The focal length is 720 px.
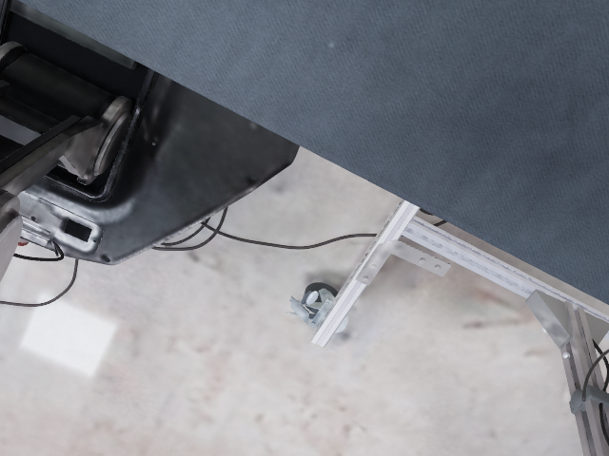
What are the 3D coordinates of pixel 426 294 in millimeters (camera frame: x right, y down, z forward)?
(248, 134, 1447)

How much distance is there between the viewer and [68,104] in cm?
85.9

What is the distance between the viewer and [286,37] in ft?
0.789

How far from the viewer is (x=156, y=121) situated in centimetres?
93.7

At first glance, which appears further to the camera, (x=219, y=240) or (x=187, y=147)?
(x=219, y=240)

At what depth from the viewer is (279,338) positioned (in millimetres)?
1573

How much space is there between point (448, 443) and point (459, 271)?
1.719 feet

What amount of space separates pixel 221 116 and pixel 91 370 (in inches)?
39.95

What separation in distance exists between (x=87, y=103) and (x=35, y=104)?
5.9cm

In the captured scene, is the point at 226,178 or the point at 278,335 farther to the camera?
the point at 278,335

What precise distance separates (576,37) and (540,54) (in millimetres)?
12

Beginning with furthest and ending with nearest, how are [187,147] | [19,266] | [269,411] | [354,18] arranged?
[269,411] > [19,266] > [187,147] > [354,18]

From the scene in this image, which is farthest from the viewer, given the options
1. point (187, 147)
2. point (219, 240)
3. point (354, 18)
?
point (219, 240)

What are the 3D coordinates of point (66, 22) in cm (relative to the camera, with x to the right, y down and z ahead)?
(-8.2, -7.1, 24.8)

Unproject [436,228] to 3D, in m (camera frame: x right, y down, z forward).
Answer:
(0.228, 0.001, 1.230)

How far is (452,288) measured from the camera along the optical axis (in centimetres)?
143.0

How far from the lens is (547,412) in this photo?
1.599 metres

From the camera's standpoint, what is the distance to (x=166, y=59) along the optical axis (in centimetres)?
25.1

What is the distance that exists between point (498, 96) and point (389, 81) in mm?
37

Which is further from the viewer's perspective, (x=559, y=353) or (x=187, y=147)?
(x=559, y=353)

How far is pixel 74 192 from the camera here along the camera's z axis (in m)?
1.006

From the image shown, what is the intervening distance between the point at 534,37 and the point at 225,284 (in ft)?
4.291

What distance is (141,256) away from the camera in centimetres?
148.8
